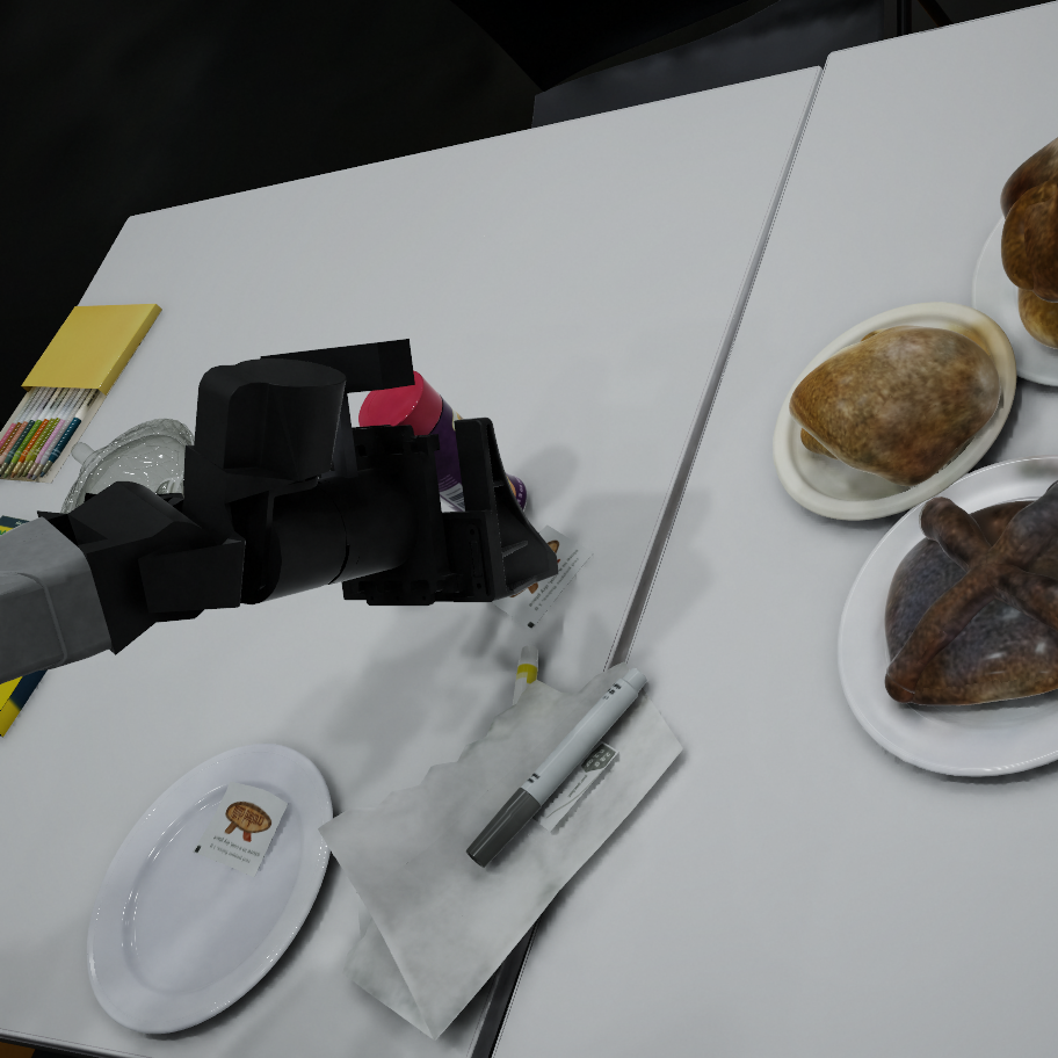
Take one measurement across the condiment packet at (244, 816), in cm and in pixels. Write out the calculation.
Physical size ≈ 5.0 cm
Edge pixels: (223, 864), (258, 788)
Apparent size = √((258 − 223)² + (864 − 788)²) = 84 px
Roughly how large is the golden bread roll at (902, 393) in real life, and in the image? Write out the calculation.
Physical size ≈ 9.4 cm
Edge pixels: (837, 458), (962, 334)
Apparent size = √((962 − 837)² + (458 − 334)²) = 176 px
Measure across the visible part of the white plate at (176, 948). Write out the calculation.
Physical size ≈ 18.9 cm
Edge pixels: (119, 1024), (299, 753)
Apparent size = √((299 − 119)² + (1024 − 753)²) = 325 px
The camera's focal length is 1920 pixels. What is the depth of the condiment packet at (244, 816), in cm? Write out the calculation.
Depth = focal length × physical size ÷ apparent size = 1920 × 5.0 ÷ 84 = 114.3 cm
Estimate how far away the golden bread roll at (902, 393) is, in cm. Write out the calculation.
Depth = focal length × physical size ÷ apparent size = 1920 × 9.4 ÷ 176 = 102.5 cm
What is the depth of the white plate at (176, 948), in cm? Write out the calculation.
Depth = focal length × physical size ÷ apparent size = 1920 × 18.9 ÷ 325 = 111.7 cm
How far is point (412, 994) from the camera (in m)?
0.998
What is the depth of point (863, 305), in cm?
116.7
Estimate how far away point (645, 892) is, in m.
0.989
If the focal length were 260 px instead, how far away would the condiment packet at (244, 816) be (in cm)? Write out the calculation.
Depth = focal length × physical size ÷ apparent size = 260 × 5.0 ÷ 84 = 15.5 cm
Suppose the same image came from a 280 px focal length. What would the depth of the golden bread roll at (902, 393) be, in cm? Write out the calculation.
Depth = focal length × physical size ÷ apparent size = 280 × 9.4 ÷ 176 = 15.0 cm
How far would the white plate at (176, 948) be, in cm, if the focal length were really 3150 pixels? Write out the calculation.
Depth = focal length × physical size ÷ apparent size = 3150 × 18.9 ÷ 325 = 183.2 cm
